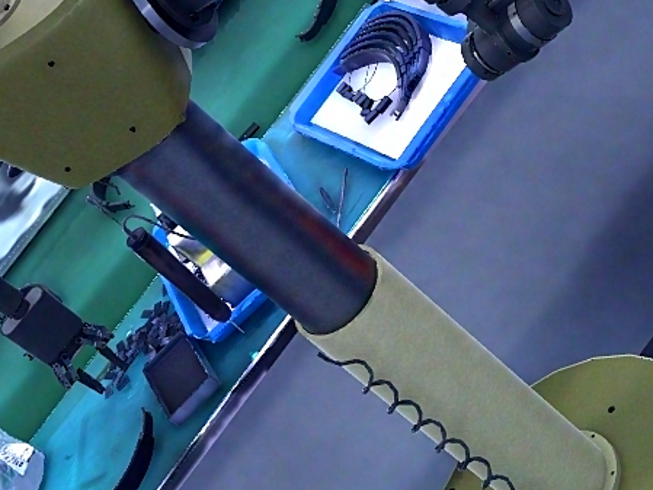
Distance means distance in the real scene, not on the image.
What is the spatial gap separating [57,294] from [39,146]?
1.18 metres

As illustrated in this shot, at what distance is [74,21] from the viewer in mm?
2182

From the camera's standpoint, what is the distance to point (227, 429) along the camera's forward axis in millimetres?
4249

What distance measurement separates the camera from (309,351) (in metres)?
4.22

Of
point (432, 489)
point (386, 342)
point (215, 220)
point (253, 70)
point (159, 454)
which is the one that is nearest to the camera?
point (215, 220)

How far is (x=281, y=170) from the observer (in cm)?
315.1

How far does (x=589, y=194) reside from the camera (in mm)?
3911

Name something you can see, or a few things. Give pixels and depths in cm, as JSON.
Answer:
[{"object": "blue tray", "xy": [326, 122], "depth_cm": 319.8}, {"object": "dark grey tray", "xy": [191, 371], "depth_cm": 304.5}]

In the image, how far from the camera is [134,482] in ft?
9.80

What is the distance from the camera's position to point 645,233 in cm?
374.4

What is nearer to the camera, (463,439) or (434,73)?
(463,439)

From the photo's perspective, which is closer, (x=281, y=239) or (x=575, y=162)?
(x=281, y=239)

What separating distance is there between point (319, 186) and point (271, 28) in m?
0.49

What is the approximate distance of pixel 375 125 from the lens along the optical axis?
3105 millimetres

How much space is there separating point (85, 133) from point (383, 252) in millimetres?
1990

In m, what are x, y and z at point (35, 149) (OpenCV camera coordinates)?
(-0.356, -0.118, 2.323)

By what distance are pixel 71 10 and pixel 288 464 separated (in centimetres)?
202.3

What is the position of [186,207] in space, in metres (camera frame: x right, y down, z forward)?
(-0.180, -0.049, 2.442)
